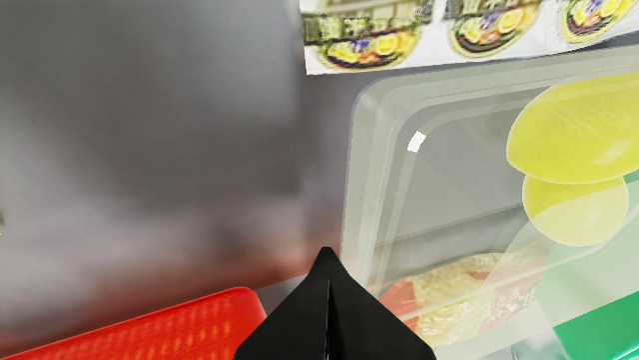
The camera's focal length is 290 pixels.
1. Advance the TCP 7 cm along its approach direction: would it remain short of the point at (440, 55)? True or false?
False
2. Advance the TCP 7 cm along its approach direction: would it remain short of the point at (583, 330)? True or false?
True
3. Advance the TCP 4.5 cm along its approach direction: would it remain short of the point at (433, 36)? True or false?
False
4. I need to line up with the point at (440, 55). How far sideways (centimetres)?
Right by 5.3 cm
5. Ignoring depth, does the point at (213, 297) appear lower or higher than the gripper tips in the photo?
Lower
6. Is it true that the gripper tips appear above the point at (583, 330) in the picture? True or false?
True
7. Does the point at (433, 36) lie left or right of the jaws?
Right
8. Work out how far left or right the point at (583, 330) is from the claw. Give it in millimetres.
Right by 268 mm
